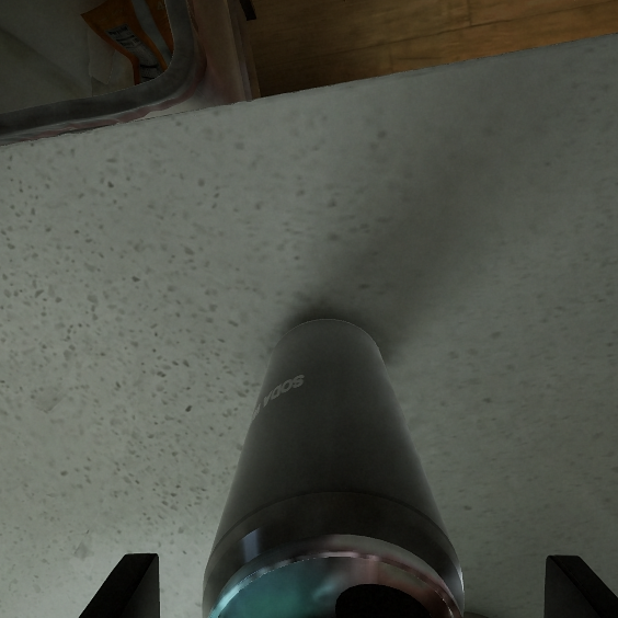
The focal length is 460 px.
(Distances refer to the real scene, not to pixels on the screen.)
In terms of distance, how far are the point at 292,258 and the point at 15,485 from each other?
204 mm

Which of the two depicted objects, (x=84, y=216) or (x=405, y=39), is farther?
(x=405, y=39)

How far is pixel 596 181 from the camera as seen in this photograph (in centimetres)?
21.6

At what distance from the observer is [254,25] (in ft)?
3.36

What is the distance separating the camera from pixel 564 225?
221mm

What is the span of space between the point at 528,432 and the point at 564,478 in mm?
37

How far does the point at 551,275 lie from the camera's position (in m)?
0.23

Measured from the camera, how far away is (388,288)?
23.2cm

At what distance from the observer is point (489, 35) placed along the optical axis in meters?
1.01

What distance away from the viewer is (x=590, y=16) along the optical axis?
996mm

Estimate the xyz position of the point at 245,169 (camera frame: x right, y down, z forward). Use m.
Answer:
(-0.030, -0.067, 0.220)

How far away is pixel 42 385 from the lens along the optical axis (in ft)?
0.82

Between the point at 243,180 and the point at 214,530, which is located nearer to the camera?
the point at 243,180

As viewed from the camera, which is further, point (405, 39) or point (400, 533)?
point (405, 39)

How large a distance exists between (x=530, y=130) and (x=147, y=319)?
0.21 meters

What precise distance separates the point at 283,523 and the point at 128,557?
35 millimetres

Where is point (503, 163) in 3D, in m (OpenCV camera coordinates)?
(0.093, -0.070, 0.216)
